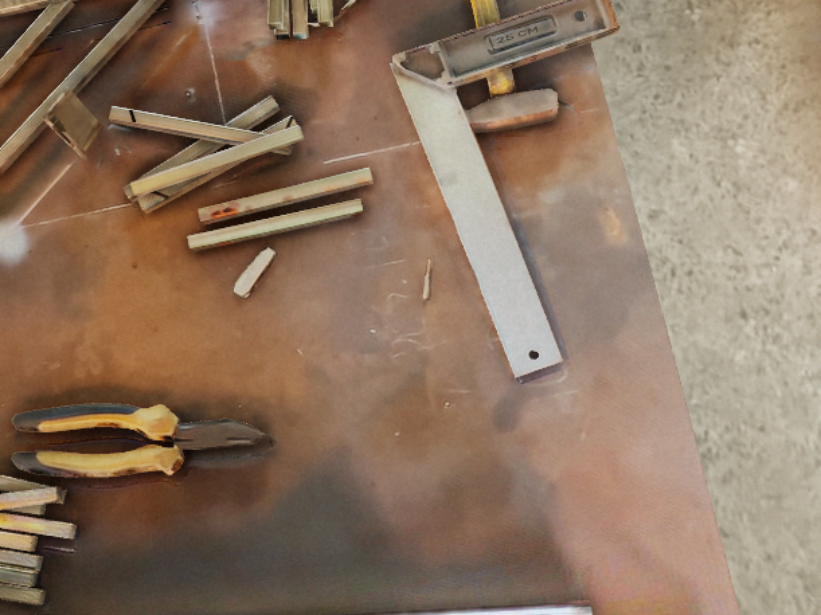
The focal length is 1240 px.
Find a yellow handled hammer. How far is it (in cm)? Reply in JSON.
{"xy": [505, 117], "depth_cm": 106.9}
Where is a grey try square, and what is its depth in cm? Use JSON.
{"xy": [476, 220], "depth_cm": 105.9}
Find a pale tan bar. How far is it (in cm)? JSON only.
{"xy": [272, 15], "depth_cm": 108.3}
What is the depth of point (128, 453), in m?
1.028
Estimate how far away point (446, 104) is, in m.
1.067
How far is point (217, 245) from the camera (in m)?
1.066
